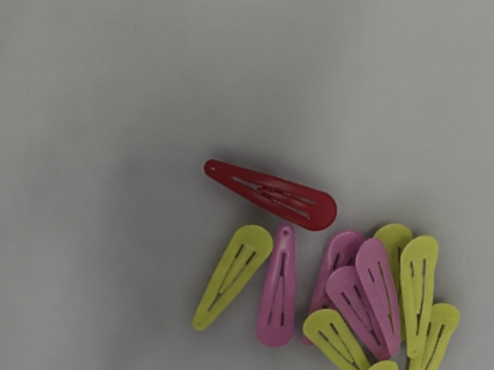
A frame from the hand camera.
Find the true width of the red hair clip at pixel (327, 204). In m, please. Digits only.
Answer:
0.011
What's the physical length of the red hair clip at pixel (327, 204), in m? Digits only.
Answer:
0.042
